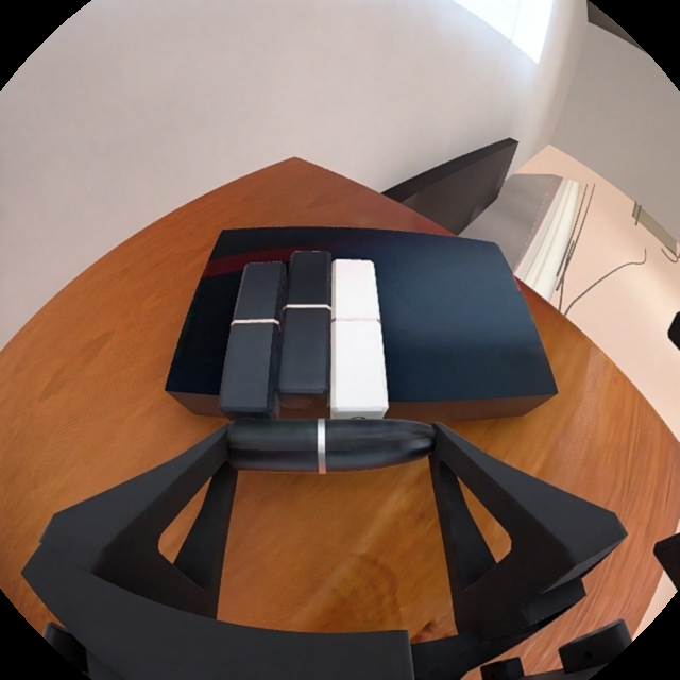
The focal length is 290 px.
The distance of the black square lipstick at (304, 287) from the black round lipstick at (289, 448) is about 70 mm.
The depth of the black square lipstick at (304, 287) is 127 mm.
Out of the spot at pixel (259, 242) and the black round lipstick at (289, 448), closest to the camera is the black round lipstick at (289, 448).
From the lens, the white square lipstick at (351, 346) is about 111 mm away.
